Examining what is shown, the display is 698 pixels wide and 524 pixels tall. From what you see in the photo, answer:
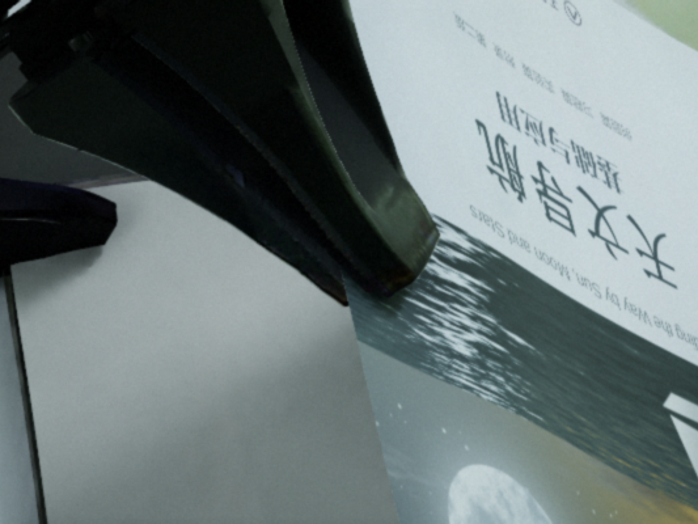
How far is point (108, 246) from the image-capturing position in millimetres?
644

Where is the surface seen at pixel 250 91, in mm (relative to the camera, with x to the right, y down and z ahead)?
(-16, -29, 450)

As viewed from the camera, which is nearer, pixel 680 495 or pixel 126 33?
pixel 126 33

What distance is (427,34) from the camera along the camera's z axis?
0.54 metres

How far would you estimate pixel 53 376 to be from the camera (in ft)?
2.06

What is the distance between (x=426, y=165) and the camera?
51.0cm

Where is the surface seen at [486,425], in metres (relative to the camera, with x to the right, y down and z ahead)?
(0.025, 0.029, 0.479)

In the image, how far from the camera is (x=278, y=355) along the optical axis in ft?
2.06

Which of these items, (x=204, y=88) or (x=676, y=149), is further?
(x=676, y=149)

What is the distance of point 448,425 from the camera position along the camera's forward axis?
469 mm

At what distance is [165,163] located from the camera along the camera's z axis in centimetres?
46.1

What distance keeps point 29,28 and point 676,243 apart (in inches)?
7.17

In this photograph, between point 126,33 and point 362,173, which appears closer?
point 126,33

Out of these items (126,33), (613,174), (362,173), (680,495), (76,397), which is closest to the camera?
(126,33)

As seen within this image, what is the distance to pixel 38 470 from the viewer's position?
0.63m

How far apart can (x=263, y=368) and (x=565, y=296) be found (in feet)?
0.37

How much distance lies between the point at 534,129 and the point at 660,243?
0.144 ft

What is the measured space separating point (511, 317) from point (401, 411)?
2.24 inches

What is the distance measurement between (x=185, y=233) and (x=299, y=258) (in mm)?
182

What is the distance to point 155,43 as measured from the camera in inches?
17.44

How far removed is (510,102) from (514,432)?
0.10m

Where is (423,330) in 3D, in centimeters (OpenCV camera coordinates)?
(1.3, 1.2, 47.9)

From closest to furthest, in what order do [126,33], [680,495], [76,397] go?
[126,33], [680,495], [76,397]
